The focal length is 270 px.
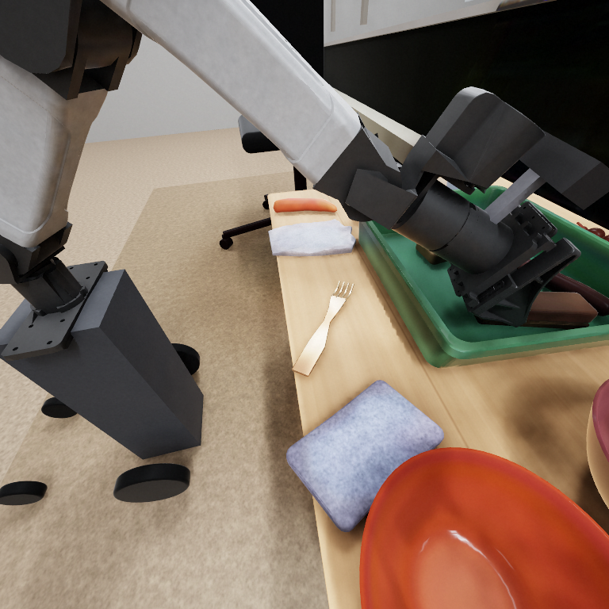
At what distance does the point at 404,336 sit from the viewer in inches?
13.13

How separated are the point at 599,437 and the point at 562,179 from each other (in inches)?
7.20

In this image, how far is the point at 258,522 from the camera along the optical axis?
569 mm

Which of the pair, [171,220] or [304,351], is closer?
[304,351]

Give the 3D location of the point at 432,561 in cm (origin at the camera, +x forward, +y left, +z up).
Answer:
(18.7, -8.8, -17.6)

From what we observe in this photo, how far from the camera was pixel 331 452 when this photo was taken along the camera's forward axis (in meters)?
0.226

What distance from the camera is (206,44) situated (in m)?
0.182

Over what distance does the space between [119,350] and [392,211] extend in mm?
427

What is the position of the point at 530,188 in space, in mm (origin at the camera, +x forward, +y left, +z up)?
(233, -193, 99)

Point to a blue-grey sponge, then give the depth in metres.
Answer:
(360,439), 0.232 metres

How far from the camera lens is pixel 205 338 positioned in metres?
0.940

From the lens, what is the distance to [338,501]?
202 millimetres

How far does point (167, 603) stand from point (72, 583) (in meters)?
0.196

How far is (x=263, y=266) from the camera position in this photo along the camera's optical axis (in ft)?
4.040

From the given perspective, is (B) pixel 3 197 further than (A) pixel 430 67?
No

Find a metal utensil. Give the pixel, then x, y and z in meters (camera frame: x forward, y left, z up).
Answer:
(337, 303), at (0.373, -0.045, 0.002)

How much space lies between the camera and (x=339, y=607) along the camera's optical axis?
6.96 inches

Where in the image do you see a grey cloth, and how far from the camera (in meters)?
(305, 245), 0.481 meters

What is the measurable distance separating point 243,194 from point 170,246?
692 millimetres

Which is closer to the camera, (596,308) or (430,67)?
(596,308)
